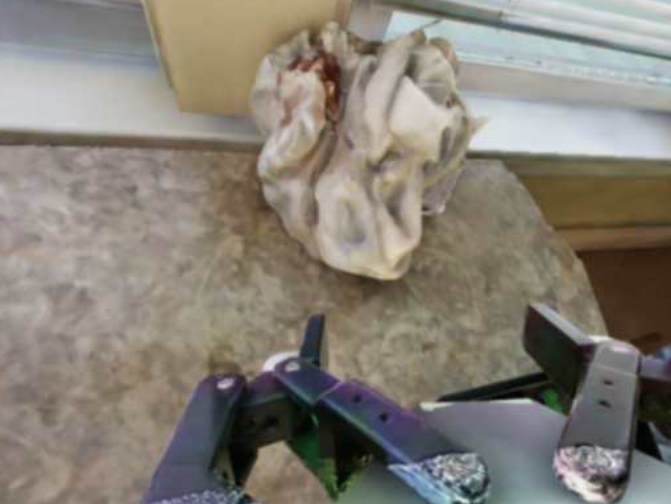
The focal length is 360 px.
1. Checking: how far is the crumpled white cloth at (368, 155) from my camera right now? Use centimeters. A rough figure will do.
Roughly 24 cm
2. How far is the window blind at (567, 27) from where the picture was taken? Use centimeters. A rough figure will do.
Roughly 36 cm
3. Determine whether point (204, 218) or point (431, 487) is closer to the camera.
Point (431, 487)
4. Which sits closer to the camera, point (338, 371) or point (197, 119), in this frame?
Point (338, 371)
